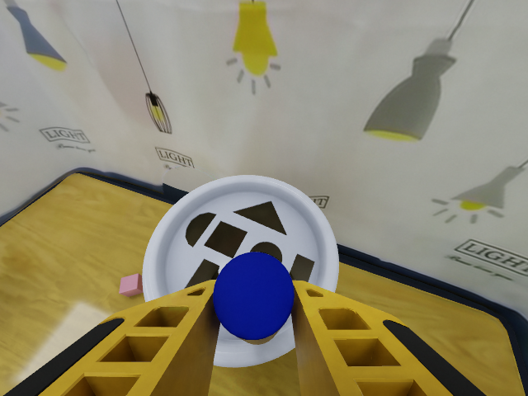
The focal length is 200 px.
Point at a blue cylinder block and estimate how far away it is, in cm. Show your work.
Pixel: (238, 289)
Edge pixels: (217, 275), (289, 316)
Span in the image = sqrt((289 - 217)**2 + (316 - 275)**2) = 83 px
Physical span ~ 2.8 cm
Depth = focal length * physical span / span in the image = 200 * 2.8 / 83 = 6.7 cm
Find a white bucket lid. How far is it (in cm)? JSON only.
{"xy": [308, 224], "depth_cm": 21.7}
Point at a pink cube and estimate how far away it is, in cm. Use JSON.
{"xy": [129, 288], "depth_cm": 34.3}
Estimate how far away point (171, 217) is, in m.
0.20
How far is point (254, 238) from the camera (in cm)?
20.8
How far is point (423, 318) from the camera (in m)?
0.34
